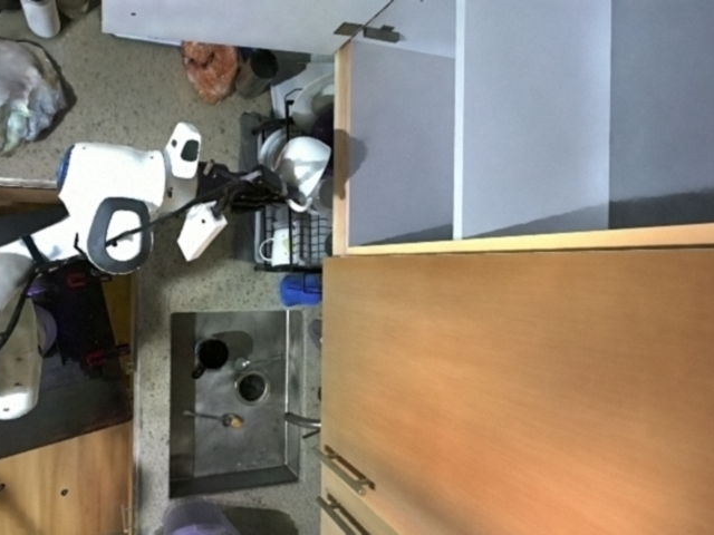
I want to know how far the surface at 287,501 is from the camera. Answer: It's roughly 1680 mm from the lens.
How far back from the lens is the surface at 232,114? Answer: I'd say 1602 mm.
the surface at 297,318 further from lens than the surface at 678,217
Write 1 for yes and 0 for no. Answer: 1
